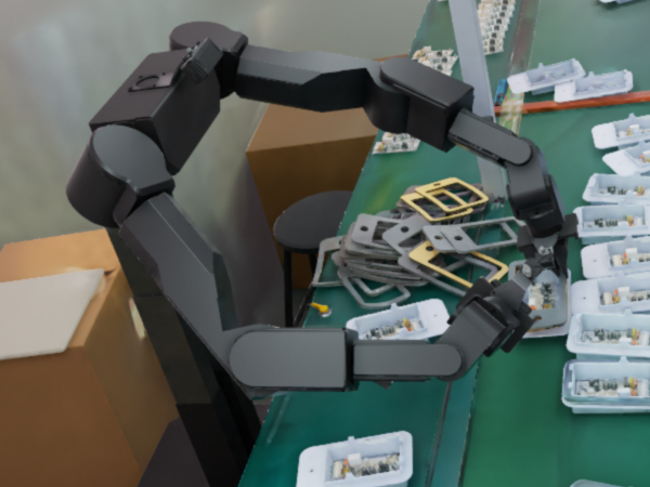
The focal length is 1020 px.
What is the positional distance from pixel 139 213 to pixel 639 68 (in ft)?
4.74

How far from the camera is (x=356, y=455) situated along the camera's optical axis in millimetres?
1543

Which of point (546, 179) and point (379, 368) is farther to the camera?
point (546, 179)

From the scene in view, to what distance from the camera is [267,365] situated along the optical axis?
1.40 metres

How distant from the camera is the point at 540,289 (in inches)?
70.77

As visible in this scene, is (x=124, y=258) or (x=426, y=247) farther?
(x=426, y=247)

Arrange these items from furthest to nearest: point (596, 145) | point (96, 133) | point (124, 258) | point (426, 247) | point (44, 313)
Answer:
1. point (44, 313)
2. point (596, 145)
3. point (426, 247)
4. point (124, 258)
5. point (96, 133)

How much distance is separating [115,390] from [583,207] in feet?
4.14

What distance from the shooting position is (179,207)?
5.002 feet

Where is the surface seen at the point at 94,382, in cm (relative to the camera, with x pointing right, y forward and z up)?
(-55.4, 247.9, -33.5)

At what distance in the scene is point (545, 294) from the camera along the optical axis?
69.47 inches

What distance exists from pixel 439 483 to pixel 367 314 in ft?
1.47

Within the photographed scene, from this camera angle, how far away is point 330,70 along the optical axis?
5.871ft

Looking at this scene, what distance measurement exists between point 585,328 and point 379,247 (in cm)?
45.4

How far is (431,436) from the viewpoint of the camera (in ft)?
5.17

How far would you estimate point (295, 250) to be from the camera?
8.758ft

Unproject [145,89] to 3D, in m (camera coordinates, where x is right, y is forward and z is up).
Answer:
(-0.290, 1.653, 0.250)
